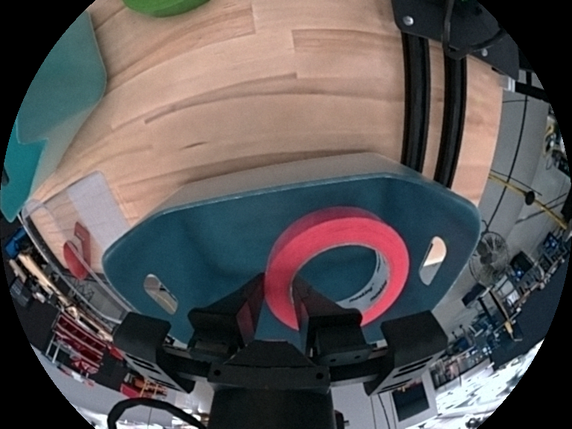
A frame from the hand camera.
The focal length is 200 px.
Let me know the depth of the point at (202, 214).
roughly 21.5 cm
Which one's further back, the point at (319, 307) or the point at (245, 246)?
the point at (245, 246)
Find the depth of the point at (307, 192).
roughly 20.2 cm
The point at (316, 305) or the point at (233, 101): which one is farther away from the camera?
the point at (233, 101)
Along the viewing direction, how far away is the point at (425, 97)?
roughly 12.6 cm
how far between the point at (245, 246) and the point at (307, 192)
roughly 10.6 cm
